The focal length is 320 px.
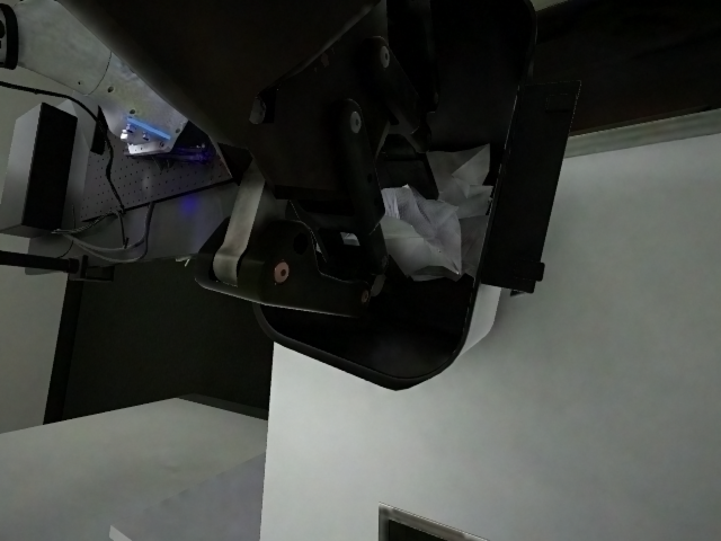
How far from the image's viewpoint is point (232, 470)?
30.77 inches

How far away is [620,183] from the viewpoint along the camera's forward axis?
24.9 cm

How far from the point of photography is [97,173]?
2.945ft

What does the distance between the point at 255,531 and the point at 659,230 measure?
28.59 inches

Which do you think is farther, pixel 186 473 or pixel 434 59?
pixel 186 473

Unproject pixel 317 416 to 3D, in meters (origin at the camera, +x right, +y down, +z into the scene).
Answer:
(-0.046, 0.156, 0.346)

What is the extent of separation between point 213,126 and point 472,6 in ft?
0.493

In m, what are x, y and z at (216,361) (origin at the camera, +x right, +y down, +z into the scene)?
(-0.727, 0.459, 1.640)

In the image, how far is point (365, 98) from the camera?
0.106 meters

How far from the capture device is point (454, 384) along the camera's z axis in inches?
11.22

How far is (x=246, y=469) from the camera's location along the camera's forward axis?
0.792 metres

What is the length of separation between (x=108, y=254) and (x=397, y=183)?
3.065 ft

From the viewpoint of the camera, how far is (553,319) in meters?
0.257

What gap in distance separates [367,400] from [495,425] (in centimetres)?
11.7

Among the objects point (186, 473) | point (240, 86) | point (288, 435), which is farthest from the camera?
point (186, 473)

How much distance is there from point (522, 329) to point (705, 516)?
0.149 m

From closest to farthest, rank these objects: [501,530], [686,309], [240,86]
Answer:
[240,86]
[686,309]
[501,530]

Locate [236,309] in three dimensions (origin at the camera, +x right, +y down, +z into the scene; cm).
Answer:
(-62.6, 19.5, 162.8)

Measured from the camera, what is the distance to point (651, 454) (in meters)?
0.219

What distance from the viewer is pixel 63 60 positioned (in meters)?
0.500

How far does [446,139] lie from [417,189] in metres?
0.121

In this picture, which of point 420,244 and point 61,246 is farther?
point 61,246

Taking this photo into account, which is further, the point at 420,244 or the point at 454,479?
the point at 454,479
